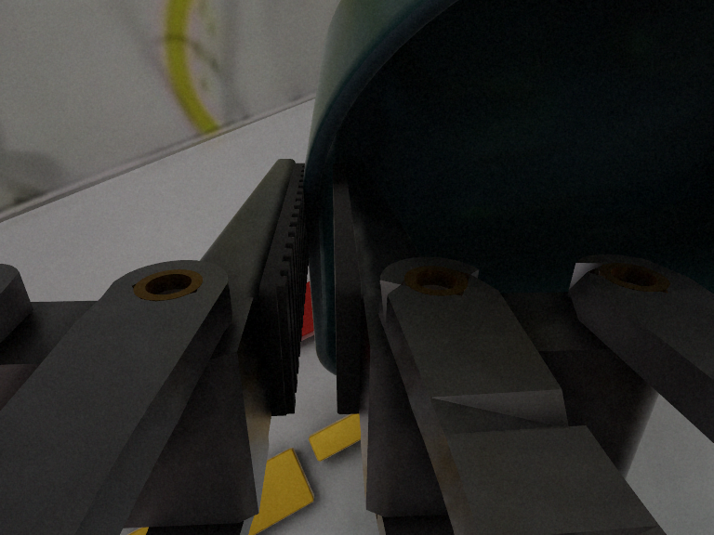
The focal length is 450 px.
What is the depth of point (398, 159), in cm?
15.9
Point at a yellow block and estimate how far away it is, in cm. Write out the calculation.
Pixel: (320, 443)
Opposite edges: (331, 424), (344, 448)
Apparent size = √((344 − 331)² + (448 − 424)²) = 27 px
True size ≈ 1.3 cm
Depth = focal length × true size ÷ apparent size = 450 × 1.3 ÷ 27 = 21.7 cm
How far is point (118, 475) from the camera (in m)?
0.02
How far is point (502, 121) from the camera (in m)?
0.15
